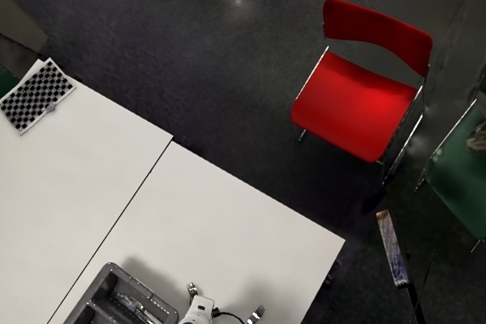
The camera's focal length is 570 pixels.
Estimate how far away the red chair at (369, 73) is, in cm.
235.3
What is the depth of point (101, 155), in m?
2.21
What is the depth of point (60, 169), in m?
2.21
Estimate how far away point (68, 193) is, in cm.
216.6
